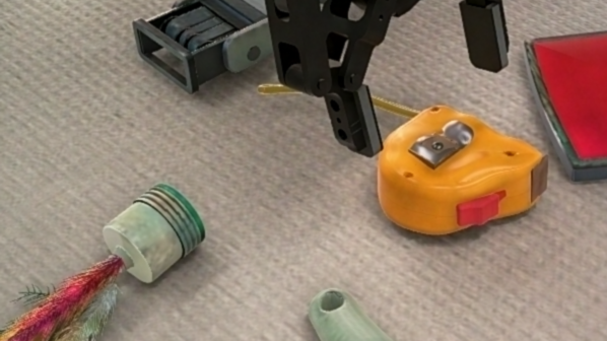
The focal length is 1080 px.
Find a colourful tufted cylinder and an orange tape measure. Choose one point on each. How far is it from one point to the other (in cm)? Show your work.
Colourful tufted cylinder: pixel (155, 225), depth ≈ 51.9 cm
Orange tape measure: pixel (439, 149), depth ≈ 54.5 cm
Offset across the image ≈ 14.3 cm
Depth offset = 54.5 - 51.9 = 2.6 cm
Distance = √(offset across the image² + depth offset²) = √(14.3² + 2.6²) = 14.5 cm
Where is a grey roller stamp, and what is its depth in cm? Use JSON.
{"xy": [203, 23], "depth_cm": 66.6}
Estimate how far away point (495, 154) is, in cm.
54.1
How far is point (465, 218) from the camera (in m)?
0.535
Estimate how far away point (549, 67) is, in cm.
63.9
